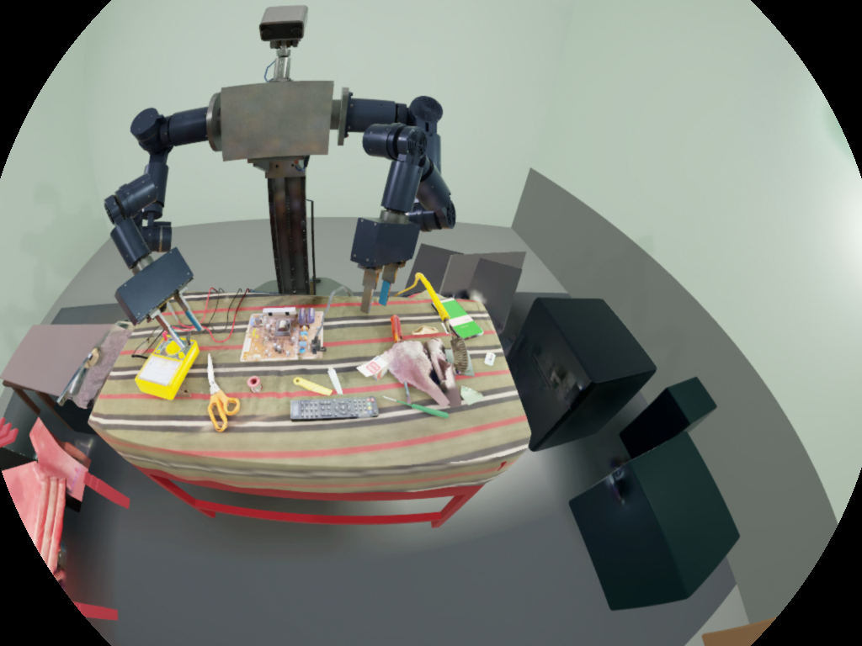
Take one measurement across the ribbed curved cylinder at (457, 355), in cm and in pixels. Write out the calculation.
Real size ≈ 8.2 cm
Edges: (452, 339), (463, 374)
Size in pixels = √((463 − 452)² + (374 − 339)²) = 37 px
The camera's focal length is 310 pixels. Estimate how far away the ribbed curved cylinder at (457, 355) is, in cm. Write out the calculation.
Distance from the camera = focal length × real size / size in pixels = 310 × 8.2 / 37 = 68.7 cm
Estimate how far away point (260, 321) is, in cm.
71.1
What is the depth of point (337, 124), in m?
0.695
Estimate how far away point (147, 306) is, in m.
0.403
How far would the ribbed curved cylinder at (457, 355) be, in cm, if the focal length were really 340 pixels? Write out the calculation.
Distance from the camera = focal length × real size / size in pixels = 340 × 8.2 / 37 = 75.4 cm
